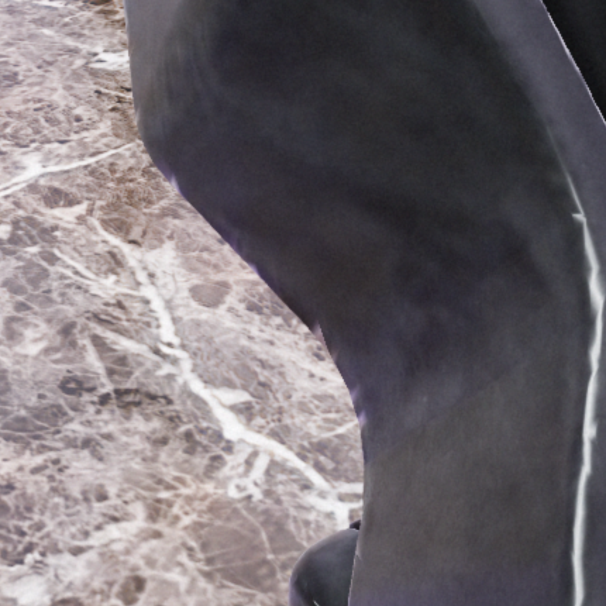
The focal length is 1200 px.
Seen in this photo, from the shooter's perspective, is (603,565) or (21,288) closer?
(603,565)

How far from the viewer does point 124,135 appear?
547mm

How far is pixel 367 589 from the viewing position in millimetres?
64

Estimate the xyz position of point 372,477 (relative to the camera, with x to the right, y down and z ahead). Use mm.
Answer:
(4, 10, 68)

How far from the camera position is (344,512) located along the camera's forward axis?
0.354m

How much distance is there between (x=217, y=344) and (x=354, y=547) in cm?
33.9

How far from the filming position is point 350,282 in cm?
6.6

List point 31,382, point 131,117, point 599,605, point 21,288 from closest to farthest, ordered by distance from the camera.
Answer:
point 599,605, point 31,382, point 21,288, point 131,117

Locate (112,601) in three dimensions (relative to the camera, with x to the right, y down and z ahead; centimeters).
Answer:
(-5.2, 8.1, 32.7)

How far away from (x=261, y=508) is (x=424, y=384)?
299 millimetres

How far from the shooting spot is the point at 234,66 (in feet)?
0.207

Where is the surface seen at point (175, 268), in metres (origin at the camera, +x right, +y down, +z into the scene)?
(-0.049, -0.013, 0.458)

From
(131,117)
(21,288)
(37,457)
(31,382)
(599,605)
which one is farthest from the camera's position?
(131,117)

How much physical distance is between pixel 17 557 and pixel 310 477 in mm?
89

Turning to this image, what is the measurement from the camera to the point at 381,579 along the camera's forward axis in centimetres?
6.2

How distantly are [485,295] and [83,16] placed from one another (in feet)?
2.108

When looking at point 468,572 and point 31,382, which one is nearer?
point 468,572

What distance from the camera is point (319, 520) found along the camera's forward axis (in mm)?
351

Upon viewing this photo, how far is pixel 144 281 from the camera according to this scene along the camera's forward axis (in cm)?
45.1

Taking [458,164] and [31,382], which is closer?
[458,164]

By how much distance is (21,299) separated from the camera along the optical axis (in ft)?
1.451

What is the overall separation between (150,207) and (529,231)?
0.451 metres
